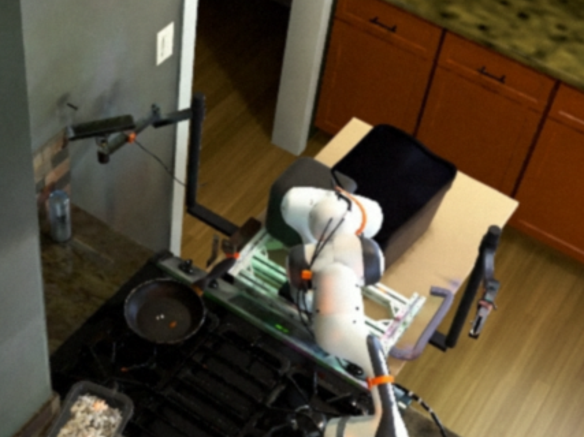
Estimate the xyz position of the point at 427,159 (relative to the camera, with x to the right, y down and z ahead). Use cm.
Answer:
(39.5, -17.4, 305.6)

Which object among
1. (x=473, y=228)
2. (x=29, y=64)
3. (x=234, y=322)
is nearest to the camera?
(x=29, y=64)

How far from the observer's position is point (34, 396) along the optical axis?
6.968ft

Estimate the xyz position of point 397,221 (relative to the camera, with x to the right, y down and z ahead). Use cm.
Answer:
(28.8, 0.9, 286.8)

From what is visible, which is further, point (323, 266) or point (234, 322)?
point (234, 322)

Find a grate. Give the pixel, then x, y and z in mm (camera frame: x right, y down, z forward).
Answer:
(164, 380), at (-312, 397, 2554)

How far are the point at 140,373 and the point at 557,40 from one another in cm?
203.8

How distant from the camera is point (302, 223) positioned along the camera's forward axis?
261.6cm

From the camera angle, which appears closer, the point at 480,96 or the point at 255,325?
the point at 255,325

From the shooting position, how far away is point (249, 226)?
3052mm

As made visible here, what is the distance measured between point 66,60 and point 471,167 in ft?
6.637

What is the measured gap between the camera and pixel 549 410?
3785mm

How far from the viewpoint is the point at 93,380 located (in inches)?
98.26

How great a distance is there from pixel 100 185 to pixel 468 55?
1.512 meters

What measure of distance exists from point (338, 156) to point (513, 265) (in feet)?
3.992

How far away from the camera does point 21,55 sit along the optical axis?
1.509 meters

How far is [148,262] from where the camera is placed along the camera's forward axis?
2834 millimetres

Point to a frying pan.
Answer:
(167,294)

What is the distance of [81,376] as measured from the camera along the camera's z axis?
2.563m
